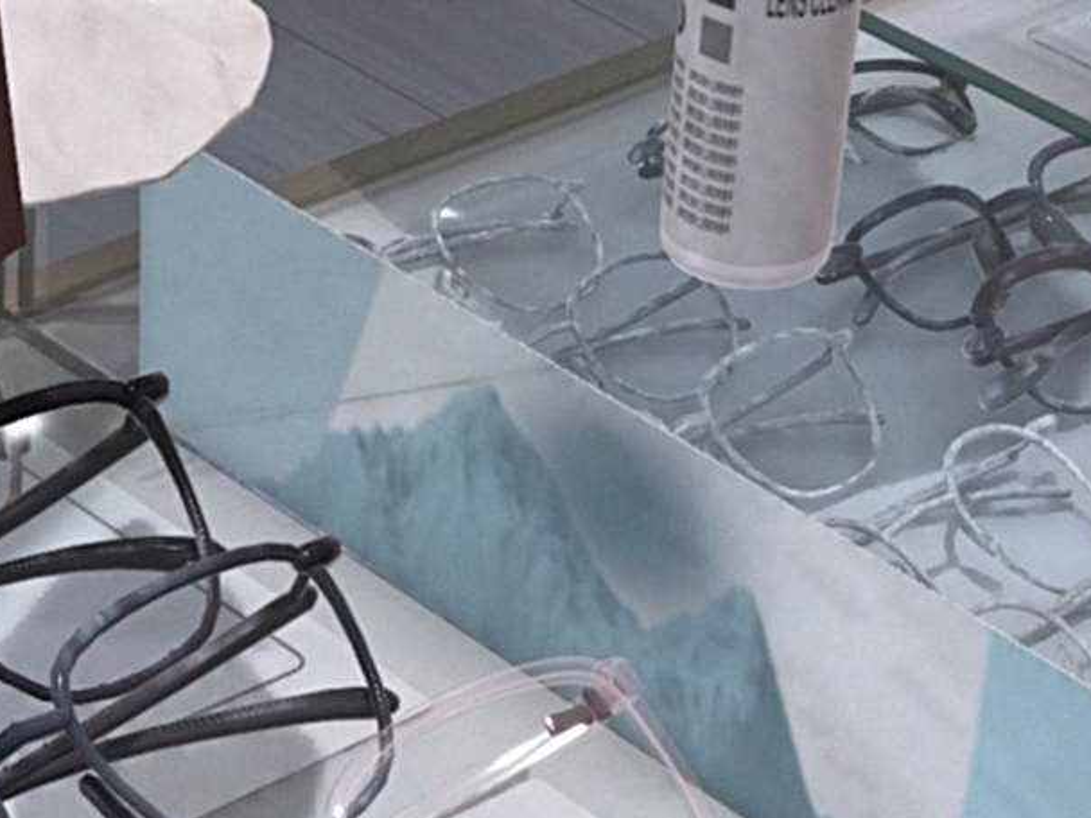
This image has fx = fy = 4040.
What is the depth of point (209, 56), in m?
0.792
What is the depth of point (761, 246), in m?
0.744
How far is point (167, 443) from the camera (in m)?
0.651
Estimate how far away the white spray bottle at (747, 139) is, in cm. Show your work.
True size ≈ 3.3 cm
Opposite edges: (667, 133), (844, 148)
Size in pixels = √((844 − 667)² + (148 − 133)²) = 178 px
Depth = focal length × true size / size in pixels = 4040 × 3.3 / 178 = 74.9 cm
